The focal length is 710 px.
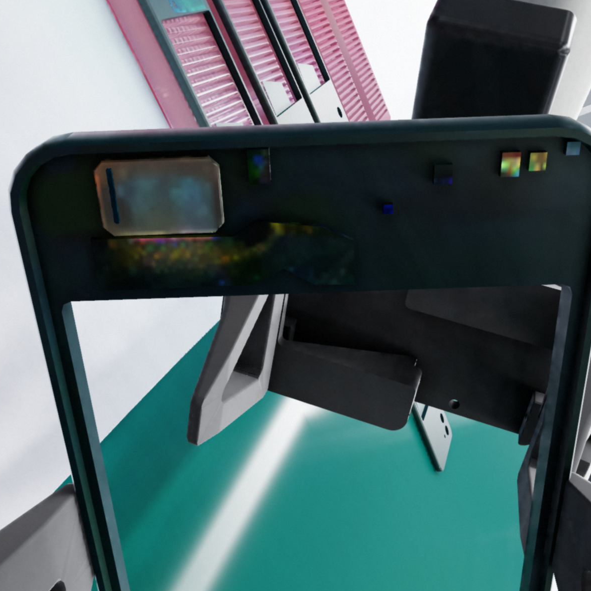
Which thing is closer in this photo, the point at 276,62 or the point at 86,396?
the point at 86,396

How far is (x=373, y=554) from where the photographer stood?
49.0 centimetres

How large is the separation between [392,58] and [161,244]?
0.957 m

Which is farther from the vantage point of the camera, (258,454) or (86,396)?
(258,454)

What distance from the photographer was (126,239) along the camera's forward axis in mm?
90

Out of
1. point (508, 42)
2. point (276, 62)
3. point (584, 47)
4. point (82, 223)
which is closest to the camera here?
point (82, 223)

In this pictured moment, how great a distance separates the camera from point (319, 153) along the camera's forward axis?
0.281 feet

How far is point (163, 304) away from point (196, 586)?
13.1 cm

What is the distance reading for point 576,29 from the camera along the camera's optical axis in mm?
347

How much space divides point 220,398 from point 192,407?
14 millimetres

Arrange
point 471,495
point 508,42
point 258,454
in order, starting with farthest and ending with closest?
point 471,495, point 258,454, point 508,42

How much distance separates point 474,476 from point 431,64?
0.631 meters

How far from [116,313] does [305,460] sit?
0.180 metres

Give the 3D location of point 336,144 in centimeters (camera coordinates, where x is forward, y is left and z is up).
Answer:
(8.3, -0.5, 1.8)

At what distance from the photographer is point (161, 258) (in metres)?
0.091

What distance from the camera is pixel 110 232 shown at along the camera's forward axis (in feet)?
0.292

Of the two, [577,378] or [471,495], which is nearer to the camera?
[577,378]

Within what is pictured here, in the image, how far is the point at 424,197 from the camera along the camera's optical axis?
0.088m

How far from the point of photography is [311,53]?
2.023ft

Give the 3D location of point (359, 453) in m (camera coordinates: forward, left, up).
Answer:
(0.518, -0.047, -0.115)

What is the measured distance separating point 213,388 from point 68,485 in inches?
3.03

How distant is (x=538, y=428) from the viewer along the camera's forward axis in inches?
8.85

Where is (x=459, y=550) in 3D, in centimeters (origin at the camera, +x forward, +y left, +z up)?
(65.4, -15.1, -23.5)
